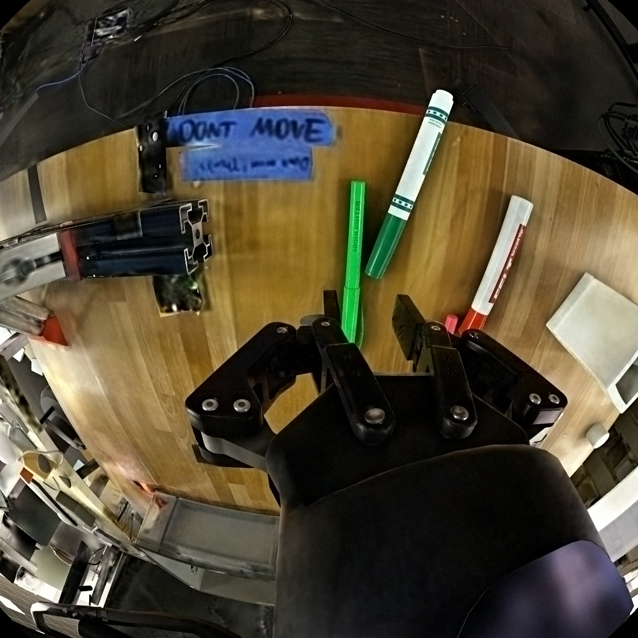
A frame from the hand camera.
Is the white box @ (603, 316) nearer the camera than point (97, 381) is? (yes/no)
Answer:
yes
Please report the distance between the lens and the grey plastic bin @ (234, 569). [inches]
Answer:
11.9 in
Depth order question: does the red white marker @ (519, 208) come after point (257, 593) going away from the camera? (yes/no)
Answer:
no
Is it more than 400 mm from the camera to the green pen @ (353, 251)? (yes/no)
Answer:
no
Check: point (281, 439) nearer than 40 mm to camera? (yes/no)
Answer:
no
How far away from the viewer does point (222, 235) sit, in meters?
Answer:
0.203 m
